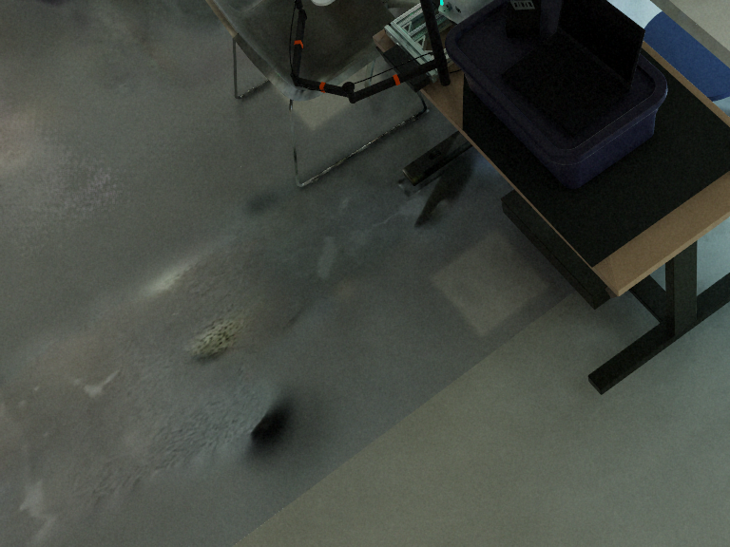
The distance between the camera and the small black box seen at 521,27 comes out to 394 cm.
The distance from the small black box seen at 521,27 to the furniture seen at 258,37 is 121 cm.
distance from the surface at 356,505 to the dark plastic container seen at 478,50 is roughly 150 cm
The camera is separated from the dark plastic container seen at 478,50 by 398 cm.
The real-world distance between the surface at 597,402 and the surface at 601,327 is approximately 27 cm.
